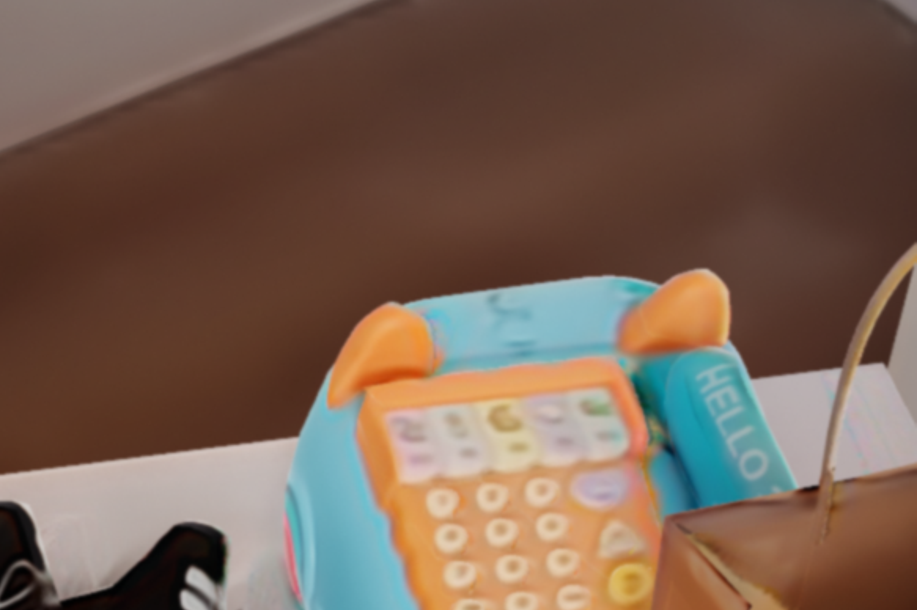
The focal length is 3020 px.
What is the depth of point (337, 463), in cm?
86.3
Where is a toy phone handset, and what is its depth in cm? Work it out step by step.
Location: (724, 436)
Endpoints: (673, 451), (761, 411)
Size in pixels = √((761 - 673)² + (451 - 411)²) = 97 px
Actual size ≈ 2.7 cm
Depth = focal length · actual size / size in pixels = 3020 · 2.7 / 97 = 84.1 cm
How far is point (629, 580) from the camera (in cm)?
81.8
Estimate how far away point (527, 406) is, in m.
0.852
